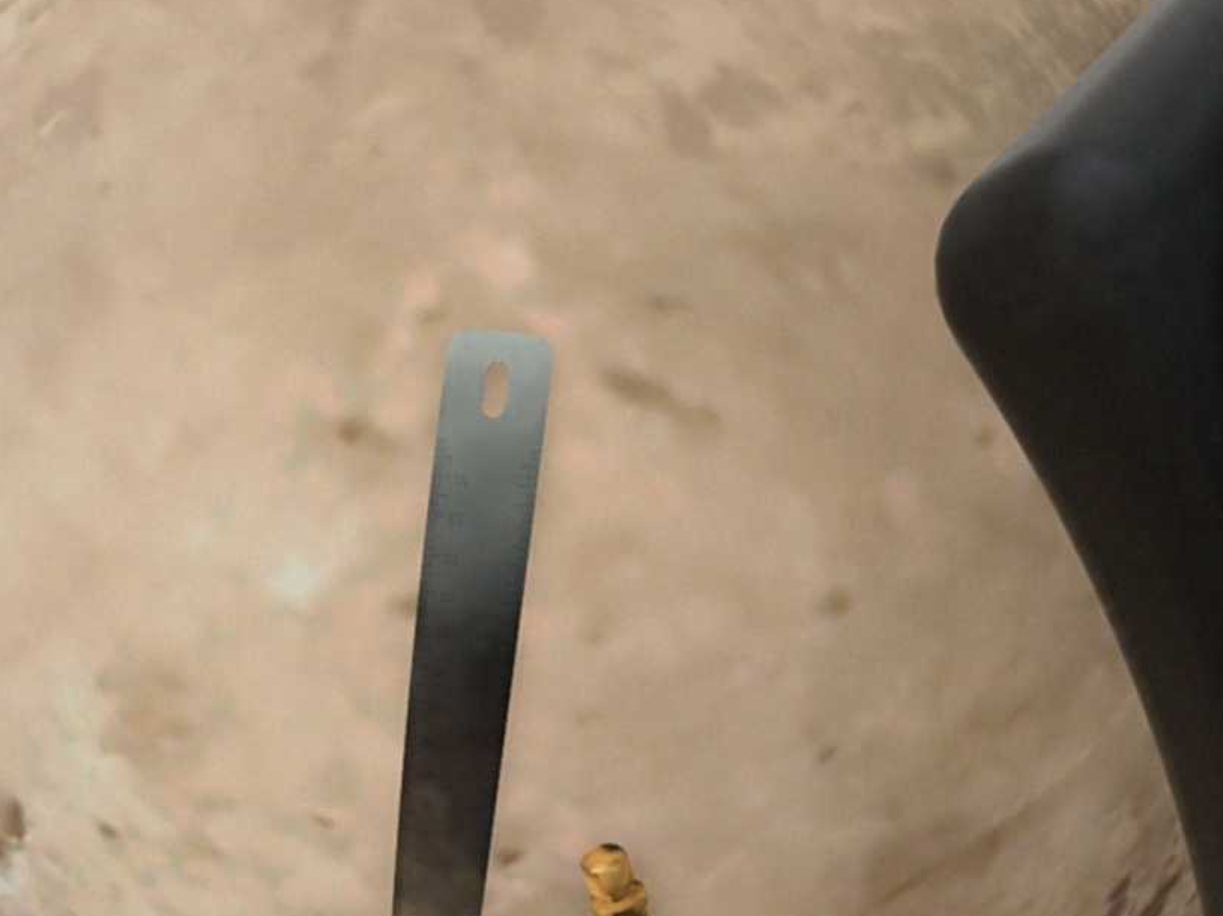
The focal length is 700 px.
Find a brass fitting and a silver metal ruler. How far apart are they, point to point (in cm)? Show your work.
Brass fitting: pixel (607, 901), depth ≈ 17.8 cm
Silver metal ruler: pixel (465, 647), depth ≈ 18.5 cm
Gap across the image ≈ 8.8 cm
Depth gap = 18.5 - 17.8 = 0.7 cm
Distance = sqrt(gap across the image^2 + depth gap^2) = sqrt(8.8^2 + 0.7^2) = 8.8 cm
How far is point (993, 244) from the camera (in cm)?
9.9
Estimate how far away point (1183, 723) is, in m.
0.11
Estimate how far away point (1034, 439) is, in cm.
11.5
